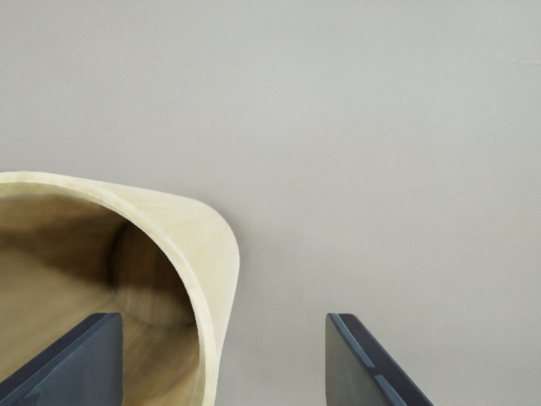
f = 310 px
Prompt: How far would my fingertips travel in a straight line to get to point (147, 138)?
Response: 15.8 centimeters.

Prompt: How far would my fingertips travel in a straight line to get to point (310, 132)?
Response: 15.6 centimeters.

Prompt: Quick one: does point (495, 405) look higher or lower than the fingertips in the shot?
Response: Lower.

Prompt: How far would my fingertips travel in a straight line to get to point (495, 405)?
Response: 22.4 centimeters.

